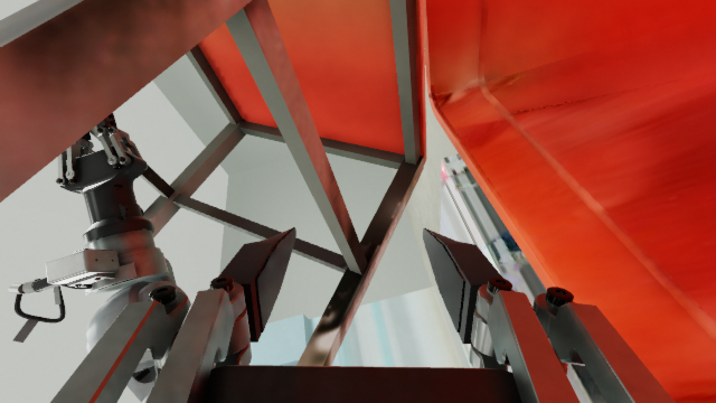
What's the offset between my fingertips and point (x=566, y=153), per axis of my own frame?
Right: 22.0 centimetres, up: 0.6 centimetres, forward: 19.6 centimetres.
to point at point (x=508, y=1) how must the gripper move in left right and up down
Right: 18.0 centimetres, up: 17.2 centimetres.
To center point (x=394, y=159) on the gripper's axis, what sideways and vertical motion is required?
Right: 5.4 centimetres, down: 2.5 centimetres.
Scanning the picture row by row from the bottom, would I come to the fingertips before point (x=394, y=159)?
Yes.
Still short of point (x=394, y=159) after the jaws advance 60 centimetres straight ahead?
No.
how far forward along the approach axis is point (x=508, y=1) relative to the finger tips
29.6 centimetres.
